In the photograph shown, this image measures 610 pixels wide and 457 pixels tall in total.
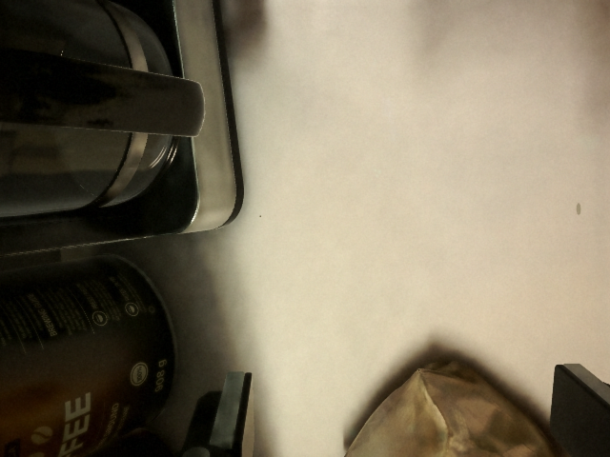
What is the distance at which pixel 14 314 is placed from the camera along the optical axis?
0.35 metres

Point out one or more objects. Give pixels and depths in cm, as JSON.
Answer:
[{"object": "coffee canister", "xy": [69, 319], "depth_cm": 38.0}]

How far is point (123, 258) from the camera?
470 millimetres

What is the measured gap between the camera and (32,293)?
37.8 cm

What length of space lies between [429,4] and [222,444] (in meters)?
0.28

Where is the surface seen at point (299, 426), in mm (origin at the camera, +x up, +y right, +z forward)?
(-145, -4, 391)

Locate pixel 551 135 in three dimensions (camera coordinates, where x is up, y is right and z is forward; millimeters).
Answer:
(49, 131, 285)

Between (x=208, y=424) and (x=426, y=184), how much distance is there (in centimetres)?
23.0

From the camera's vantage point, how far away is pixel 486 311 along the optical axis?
12.29 inches

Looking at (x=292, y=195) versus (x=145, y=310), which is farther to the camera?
(x=145, y=310)

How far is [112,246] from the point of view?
1.575 feet

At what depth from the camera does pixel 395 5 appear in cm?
32.2

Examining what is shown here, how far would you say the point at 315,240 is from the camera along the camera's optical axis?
368 mm

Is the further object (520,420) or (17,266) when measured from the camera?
(17,266)

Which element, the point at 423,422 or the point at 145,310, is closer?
the point at 423,422

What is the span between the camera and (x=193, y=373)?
442 millimetres

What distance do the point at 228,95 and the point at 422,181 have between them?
0.513 ft

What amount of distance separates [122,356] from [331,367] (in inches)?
6.27
